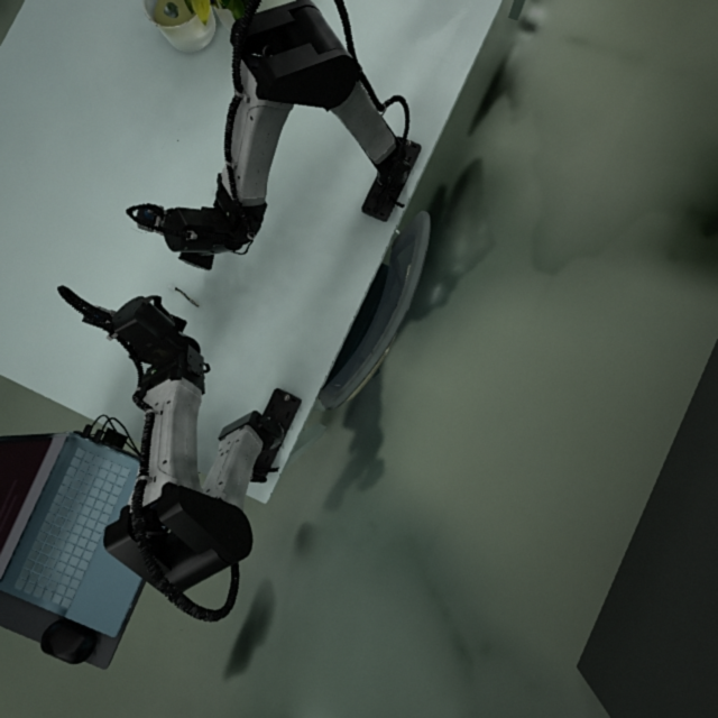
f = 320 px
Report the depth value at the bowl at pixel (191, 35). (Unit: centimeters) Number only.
78.6

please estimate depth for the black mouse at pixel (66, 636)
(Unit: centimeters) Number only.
58.1

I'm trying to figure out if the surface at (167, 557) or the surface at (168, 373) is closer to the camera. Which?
surface at (167, 557)

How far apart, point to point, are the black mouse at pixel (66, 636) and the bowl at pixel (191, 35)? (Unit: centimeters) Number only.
132.6

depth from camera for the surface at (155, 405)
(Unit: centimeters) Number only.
42.9

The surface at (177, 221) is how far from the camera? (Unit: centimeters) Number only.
51.4

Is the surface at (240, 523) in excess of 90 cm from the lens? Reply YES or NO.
NO.

